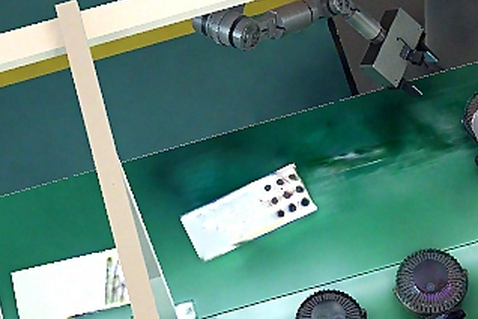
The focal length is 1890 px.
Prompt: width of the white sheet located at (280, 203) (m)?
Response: 0.12

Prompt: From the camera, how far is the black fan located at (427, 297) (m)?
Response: 4.03

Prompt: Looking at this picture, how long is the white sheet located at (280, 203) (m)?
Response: 0.28

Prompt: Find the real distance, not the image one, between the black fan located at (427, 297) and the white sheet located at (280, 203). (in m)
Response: 0.40

